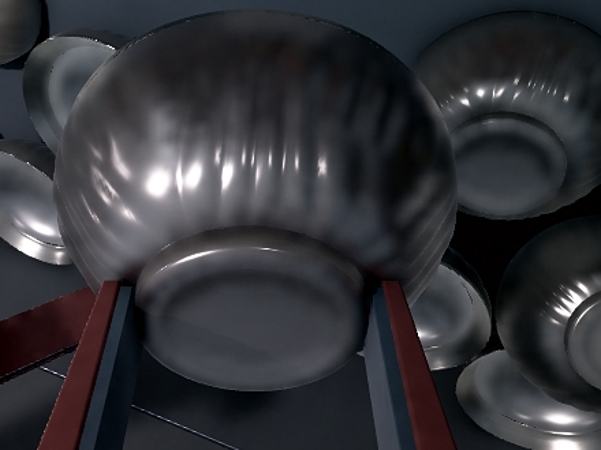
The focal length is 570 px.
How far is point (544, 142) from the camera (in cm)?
25.4
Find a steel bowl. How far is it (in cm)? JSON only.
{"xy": [228, 207], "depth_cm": 12.1}
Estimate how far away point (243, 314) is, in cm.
13.6
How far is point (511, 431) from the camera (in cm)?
41.0
